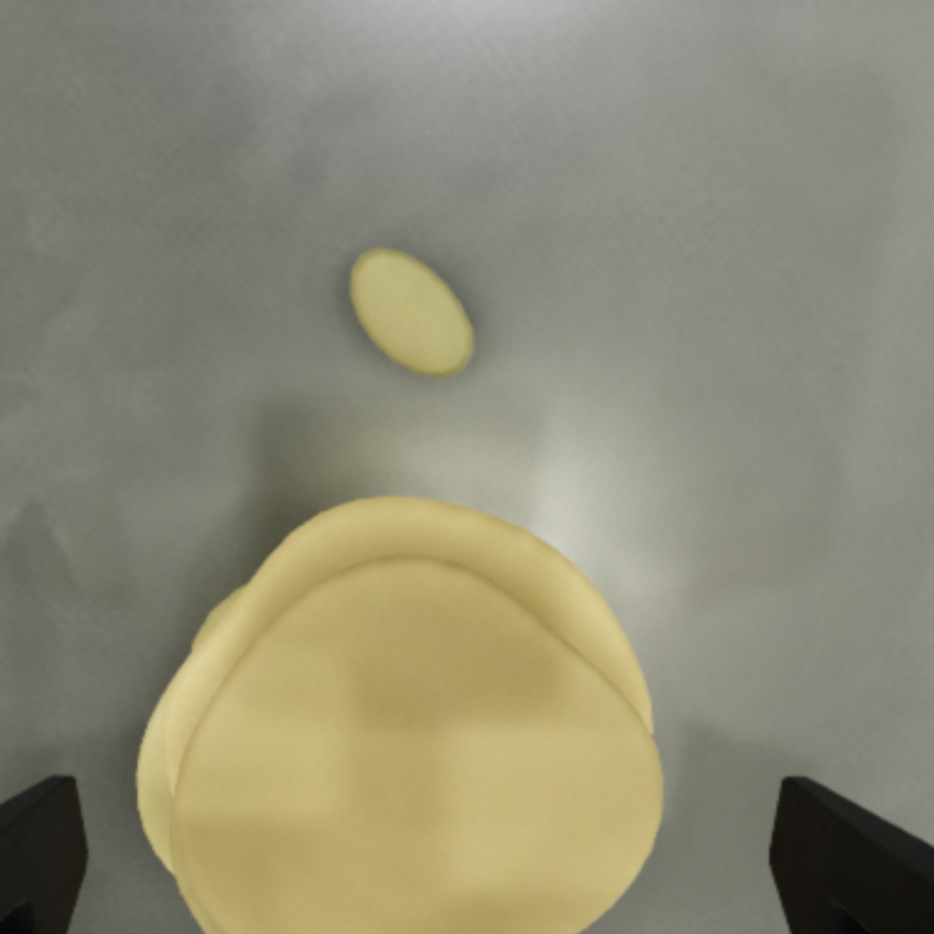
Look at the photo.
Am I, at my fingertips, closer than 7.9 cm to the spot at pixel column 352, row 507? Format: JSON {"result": true}
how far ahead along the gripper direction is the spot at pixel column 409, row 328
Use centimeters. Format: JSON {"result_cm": 3}
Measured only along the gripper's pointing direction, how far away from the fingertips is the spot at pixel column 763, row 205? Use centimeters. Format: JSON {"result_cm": 4}
